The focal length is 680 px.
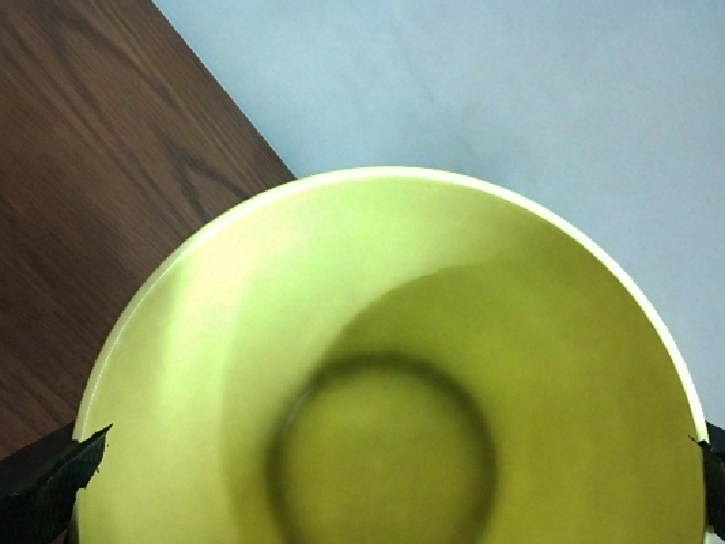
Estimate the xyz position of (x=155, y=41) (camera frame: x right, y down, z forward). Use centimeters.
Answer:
(-14.8, -16.5, 48.8)

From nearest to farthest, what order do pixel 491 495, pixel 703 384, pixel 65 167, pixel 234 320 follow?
pixel 234 320 < pixel 491 495 < pixel 65 167 < pixel 703 384

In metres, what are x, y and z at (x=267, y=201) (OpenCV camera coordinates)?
(-0.013, -0.009, 0.090)

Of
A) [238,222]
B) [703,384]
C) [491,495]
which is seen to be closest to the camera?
[238,222]

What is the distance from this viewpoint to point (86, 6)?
0.438 meters

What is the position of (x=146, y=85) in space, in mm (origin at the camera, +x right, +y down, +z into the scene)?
(-146, -127, 461)

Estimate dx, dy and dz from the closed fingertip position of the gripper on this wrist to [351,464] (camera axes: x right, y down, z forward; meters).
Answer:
(-0.006, 0.021, 0.052)

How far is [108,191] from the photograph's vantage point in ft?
1.302

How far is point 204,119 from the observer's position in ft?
1.658

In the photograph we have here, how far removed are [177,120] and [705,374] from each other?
1.863 feet

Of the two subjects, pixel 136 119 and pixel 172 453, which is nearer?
pixel 172 453

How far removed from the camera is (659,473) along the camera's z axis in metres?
0.088

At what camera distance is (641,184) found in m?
0.553

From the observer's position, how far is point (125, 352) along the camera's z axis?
3.43 inches

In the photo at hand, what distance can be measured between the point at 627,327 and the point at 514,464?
0.065 meters

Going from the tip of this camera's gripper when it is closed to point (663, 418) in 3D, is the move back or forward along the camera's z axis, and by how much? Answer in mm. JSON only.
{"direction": "back", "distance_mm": 20}

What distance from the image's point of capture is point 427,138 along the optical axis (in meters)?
0.549

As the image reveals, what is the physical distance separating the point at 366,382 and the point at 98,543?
0.294 feet

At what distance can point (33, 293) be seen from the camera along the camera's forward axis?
13.04 inches

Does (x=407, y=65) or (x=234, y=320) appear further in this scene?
(x=407, y=65)

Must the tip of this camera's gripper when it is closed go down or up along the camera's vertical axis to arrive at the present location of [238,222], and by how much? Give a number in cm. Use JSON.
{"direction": "up", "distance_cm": 3.1}

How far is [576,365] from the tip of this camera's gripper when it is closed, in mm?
32

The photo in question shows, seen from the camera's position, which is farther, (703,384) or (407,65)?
(703,384)

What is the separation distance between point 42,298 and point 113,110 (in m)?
0.145

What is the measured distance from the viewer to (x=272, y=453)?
6.25 inches

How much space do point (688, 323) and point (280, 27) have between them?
462 mm

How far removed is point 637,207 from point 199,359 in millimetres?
531
